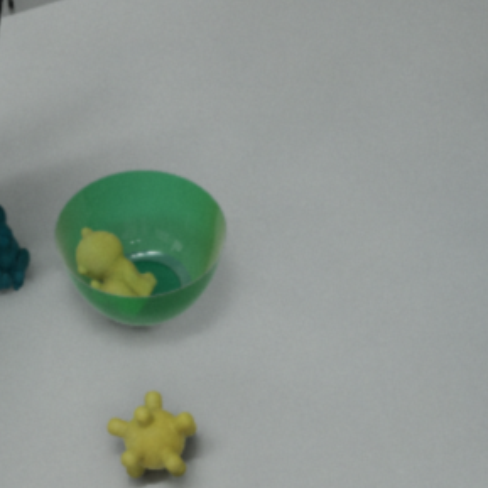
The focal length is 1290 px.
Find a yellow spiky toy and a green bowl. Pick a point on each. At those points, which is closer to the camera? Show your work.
Yellow spiky toy: at (162, 446), depth ~ 103.6 cm
Green bowl: at (164, 208), depth ~ 120.4 cm
Compare the depths: 103.6 < 120.4
Closer to the camera: yellow spiky toy
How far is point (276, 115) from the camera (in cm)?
134.2
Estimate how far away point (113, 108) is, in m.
1.360
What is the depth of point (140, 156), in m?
1.313
